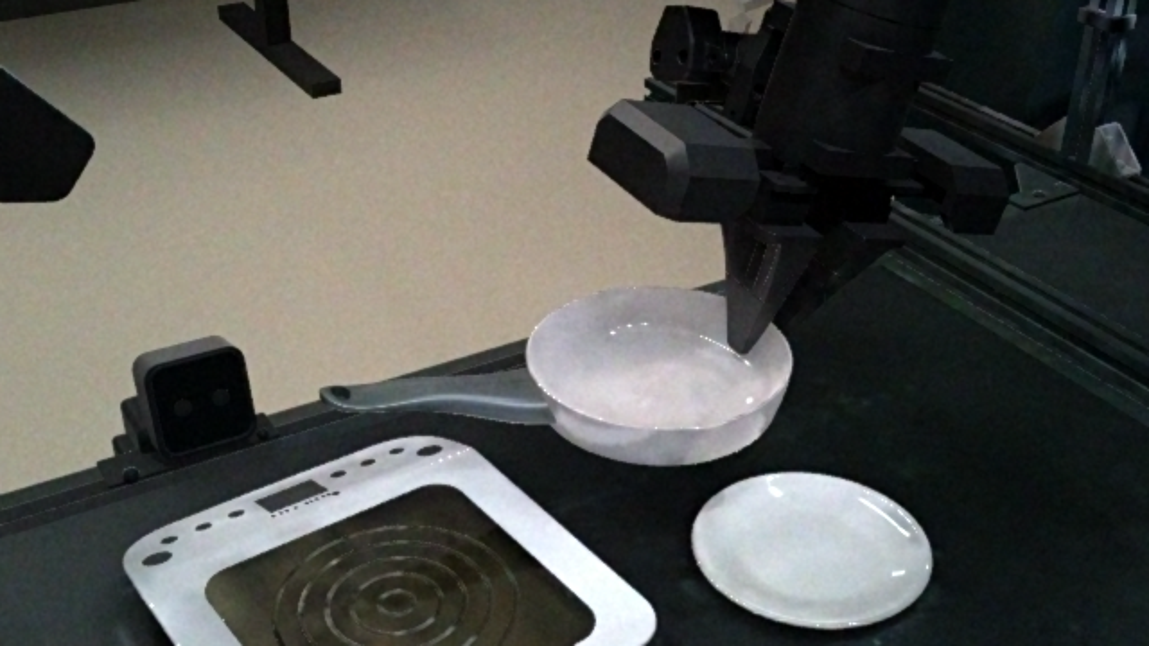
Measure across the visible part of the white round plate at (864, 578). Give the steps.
Real size ~ 9.9 cm
Edge pixels: (692, 549), (929, 549)
Size in the image = 929 - 692 = 237 px
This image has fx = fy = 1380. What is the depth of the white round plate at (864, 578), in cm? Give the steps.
Distance from the camera = focal length * real size / size in the image = 1380 * 9.9 / 237 = 57.6 cm
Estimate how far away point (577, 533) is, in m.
0.600
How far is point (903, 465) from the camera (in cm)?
64.4
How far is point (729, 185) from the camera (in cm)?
50.7
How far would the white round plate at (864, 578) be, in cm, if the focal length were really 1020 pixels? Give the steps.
Distance from the camera = focal length * real size / size in the image = 1020 * 9.9 / 237 = 42.6 cm
